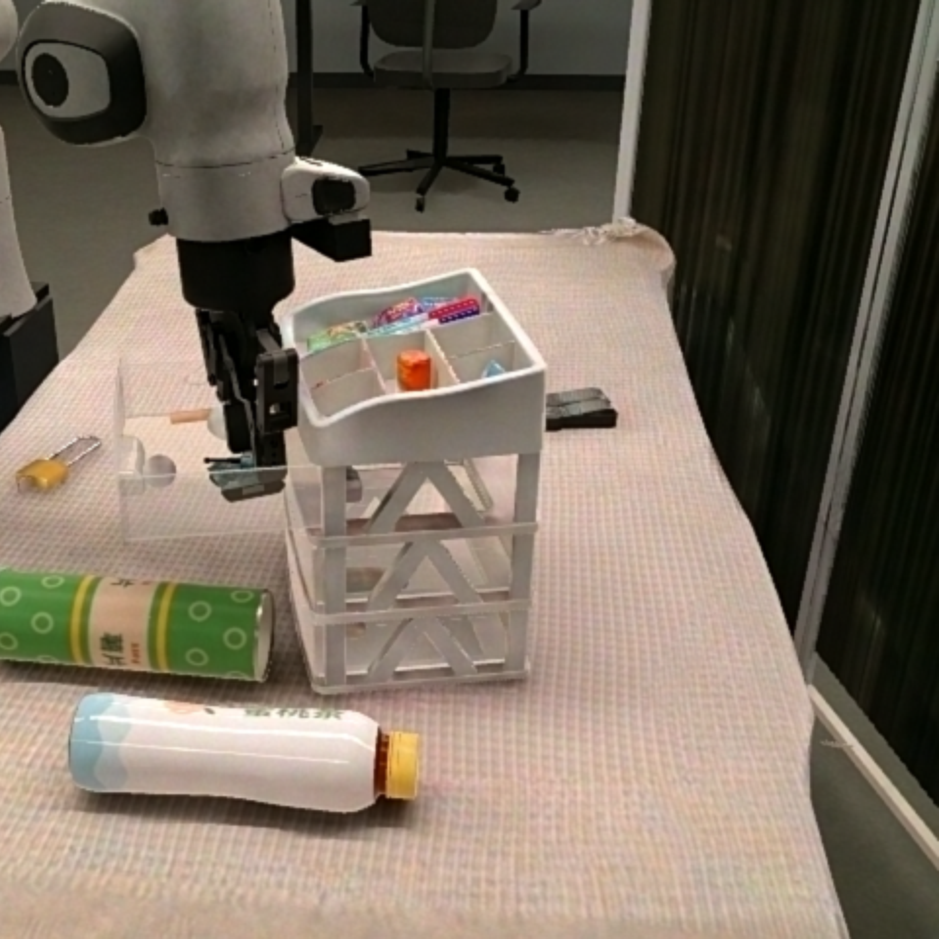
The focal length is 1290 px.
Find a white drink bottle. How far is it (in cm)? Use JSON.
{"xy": [116, 754], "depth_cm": 79.6}
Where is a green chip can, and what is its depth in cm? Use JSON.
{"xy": [231, 619], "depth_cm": 90.1}
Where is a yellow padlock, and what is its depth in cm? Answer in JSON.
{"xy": [34, 474], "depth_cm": 120.2}
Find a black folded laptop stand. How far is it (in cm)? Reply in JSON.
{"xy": [593, 413], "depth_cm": 129.7}
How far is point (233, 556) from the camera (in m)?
1.092
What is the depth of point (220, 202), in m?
0.781
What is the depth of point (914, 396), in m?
1.650
